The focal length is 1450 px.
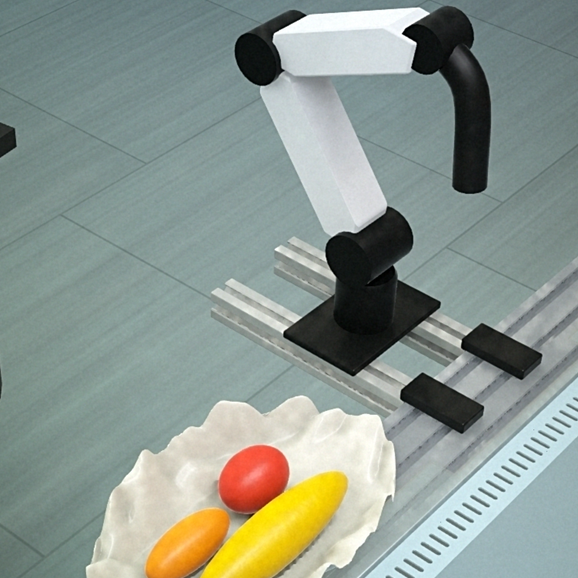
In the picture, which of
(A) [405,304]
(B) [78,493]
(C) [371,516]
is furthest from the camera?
(B) [78,493]

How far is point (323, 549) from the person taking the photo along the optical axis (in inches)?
42.66

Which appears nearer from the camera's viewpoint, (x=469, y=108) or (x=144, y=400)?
(x=469, y=108)

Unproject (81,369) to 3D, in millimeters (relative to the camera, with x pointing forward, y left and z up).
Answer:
(2385, 342, -132)

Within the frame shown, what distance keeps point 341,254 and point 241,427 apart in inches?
7.12

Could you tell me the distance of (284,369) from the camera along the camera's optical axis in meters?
2.40

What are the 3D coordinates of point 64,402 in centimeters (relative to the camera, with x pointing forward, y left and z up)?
(232.0, 36.0, -18.1)

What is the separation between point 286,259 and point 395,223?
0.17 m

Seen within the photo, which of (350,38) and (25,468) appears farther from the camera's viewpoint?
(25,468)

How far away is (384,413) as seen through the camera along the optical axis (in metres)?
1.24

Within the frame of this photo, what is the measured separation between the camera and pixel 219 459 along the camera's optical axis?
1.14 metres

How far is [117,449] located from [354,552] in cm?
125.0

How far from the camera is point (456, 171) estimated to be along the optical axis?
3.690ft

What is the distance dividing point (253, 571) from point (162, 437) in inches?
49.36

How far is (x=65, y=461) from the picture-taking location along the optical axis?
2216 mm

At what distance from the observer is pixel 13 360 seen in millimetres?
2395

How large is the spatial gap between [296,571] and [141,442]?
3.974 ft

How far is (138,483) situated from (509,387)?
0.34 meters

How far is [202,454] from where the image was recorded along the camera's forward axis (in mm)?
1136

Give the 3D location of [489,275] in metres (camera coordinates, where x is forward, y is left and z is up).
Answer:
(2.623, -0.362, 0.024)

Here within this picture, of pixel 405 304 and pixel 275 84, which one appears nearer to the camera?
pixel 275 84

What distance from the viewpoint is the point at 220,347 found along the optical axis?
244.0cm

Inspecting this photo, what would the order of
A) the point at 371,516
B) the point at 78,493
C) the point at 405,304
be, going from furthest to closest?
the point at 78,493, the point at 405,304, the point at 371,516
